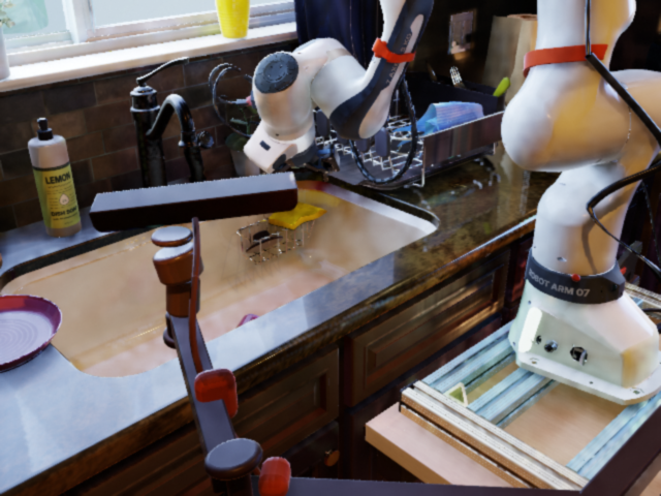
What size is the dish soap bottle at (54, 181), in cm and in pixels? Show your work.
Physical size ~ 17.6 cm
Edge pixels: (46, 140), (65, 236)
Size in the image = sqrt((65 - 46)**2 + (236 - 140)**2) = 98 px
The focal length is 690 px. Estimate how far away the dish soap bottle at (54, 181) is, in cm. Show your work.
Distance from the camera = focal length * physical size / size in the image = 690 * 17.6 / 98 = 123.9 cm
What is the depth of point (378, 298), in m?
1.06
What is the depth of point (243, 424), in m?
0.96
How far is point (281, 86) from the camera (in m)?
1.03
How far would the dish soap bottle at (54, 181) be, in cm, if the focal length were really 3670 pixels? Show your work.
Distance from the camera = focal length * physical size / size in the image = 3670 * 17.6 / 98 = 659.1 cm
